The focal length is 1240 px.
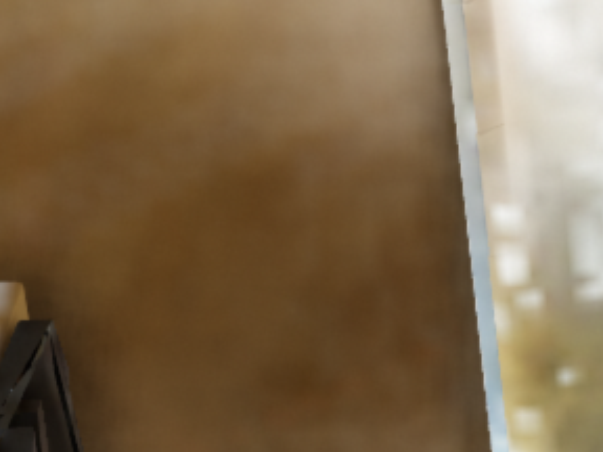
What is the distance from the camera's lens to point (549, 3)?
7.9cm

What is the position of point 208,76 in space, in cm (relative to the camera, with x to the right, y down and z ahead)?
(-0.6, -1.0, 8.5)

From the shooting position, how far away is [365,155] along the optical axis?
8.6 cm

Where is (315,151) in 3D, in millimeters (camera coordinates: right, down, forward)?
(1, -5, 86)

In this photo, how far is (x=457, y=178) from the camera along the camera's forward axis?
86mm

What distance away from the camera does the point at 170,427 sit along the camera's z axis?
0.09m

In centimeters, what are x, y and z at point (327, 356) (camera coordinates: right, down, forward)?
(0.2, 1.0, 9.0)

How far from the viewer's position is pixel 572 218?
8.3cm

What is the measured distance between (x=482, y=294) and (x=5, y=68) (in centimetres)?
3.6

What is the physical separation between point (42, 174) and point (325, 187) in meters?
0.02

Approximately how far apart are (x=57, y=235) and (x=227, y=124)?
0.01 meters

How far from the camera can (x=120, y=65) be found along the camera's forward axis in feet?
0.28

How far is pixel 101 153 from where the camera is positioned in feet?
0.28

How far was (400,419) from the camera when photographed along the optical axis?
0.09 m

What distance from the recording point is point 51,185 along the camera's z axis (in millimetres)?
87

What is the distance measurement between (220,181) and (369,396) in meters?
0.02

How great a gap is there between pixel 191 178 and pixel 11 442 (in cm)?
2.8

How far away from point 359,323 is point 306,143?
1.4 cm
